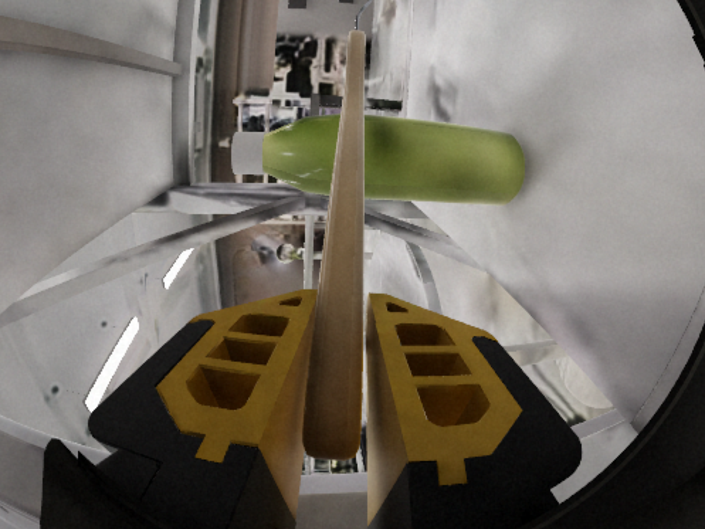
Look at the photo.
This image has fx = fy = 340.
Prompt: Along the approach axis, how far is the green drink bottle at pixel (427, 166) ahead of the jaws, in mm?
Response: 148

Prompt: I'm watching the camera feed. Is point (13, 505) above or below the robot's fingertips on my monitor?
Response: below

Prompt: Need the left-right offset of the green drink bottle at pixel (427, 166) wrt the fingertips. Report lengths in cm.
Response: 5.2 to the right

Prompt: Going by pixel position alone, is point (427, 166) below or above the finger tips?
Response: above

